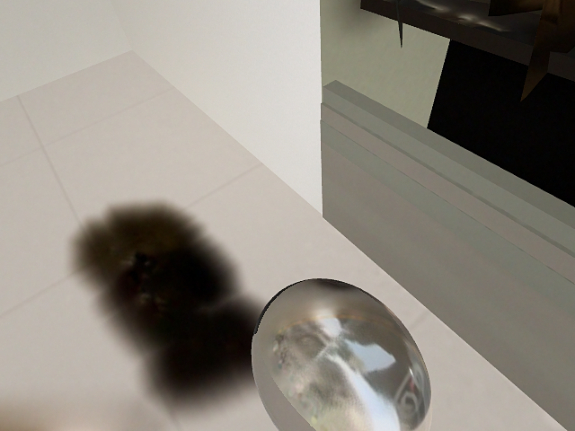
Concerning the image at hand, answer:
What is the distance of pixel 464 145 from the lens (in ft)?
2.678

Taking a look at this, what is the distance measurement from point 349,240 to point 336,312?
41.1 cm

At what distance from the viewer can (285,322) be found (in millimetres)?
445

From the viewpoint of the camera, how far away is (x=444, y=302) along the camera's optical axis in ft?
2.121

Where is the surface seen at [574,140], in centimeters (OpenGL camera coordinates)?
(51.7, 13.5, -62.4)

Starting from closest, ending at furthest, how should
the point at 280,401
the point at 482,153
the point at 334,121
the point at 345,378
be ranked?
the point at 345,378, the point at 280,401, the point at 334,121, the point at 482,153

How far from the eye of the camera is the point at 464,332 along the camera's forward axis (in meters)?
0.648

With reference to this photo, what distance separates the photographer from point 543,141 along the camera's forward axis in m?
0.669

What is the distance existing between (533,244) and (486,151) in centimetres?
42.0

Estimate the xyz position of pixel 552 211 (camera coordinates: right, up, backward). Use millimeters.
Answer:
(304, 5, -398)

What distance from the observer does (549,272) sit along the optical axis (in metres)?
0.427

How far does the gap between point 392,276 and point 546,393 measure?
0.313m

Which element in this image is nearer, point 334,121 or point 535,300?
point 535,300

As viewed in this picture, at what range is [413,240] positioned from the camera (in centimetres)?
61.9

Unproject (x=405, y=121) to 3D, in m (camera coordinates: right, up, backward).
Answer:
(0.179, 0.142, -0.524)

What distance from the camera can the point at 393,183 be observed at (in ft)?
1.897

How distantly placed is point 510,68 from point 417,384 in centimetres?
59.1

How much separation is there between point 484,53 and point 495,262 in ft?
1.404

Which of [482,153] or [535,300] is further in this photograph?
[482,153]

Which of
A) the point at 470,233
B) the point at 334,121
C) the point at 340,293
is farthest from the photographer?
the point at 334,121

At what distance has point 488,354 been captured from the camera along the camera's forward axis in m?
0.623

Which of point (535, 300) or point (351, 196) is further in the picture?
point (351, 196)

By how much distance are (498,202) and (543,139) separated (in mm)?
342
